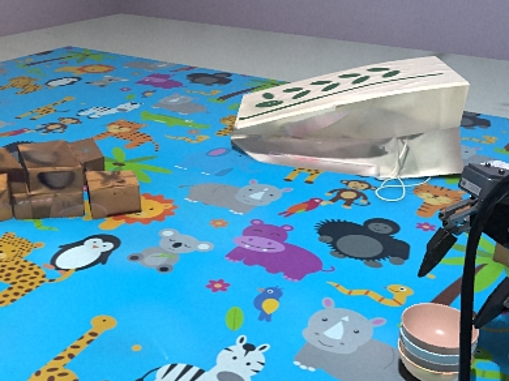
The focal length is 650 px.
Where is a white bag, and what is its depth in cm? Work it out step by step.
Position in the image: (342, 121)
Edge pixels: (249, 155), (460, 120)
Apparent size = √((460 − 249)² + (155 − 120)²) = 214 px
True size ≈ 41.6 cm
Distance = focal length × true size ÷ apparent size = 650 × 41.6 ÷ 214 = 126.4 cm
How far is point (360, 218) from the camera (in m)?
1.082
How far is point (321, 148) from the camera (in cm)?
134.6
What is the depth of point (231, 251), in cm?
97.8
